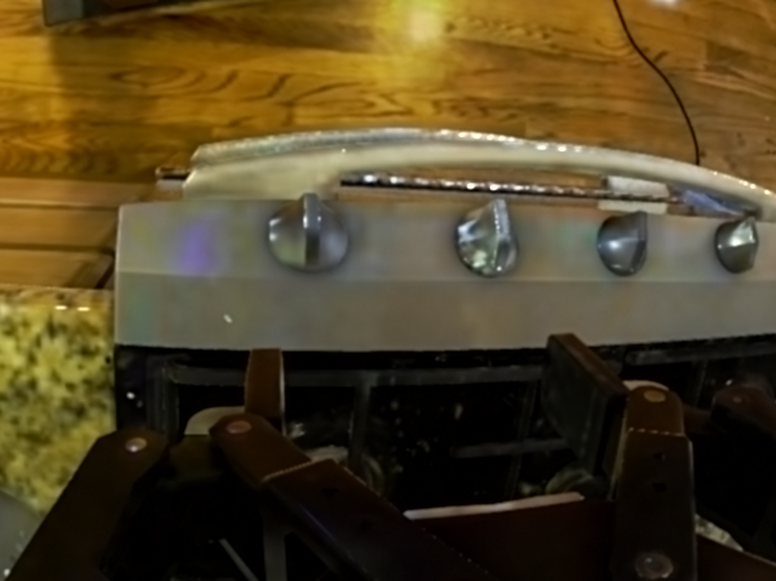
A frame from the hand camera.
The stove knob at (299, 243) is roughly 1.8 inches across.
Relative to the camera, the stove knob at (299, 243) sits at a depth of 15.5 inches.
